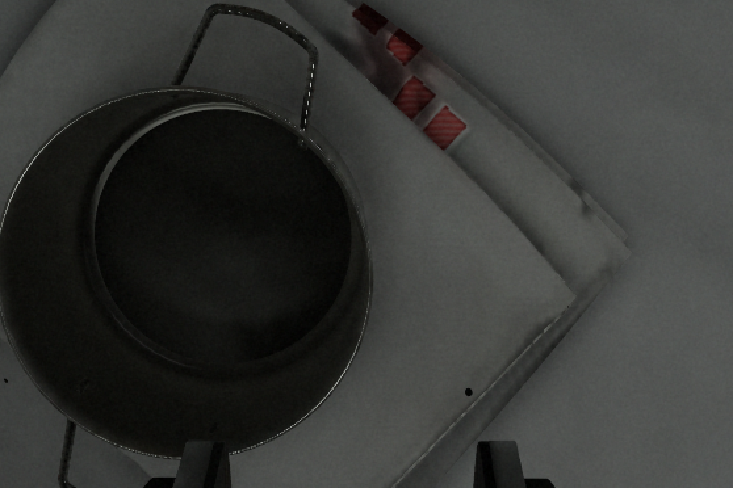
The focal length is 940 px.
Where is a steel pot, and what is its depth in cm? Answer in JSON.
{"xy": [180, 243], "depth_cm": 29.0}
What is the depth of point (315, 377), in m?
0.253
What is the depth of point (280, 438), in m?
0.292
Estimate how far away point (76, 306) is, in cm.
27.5
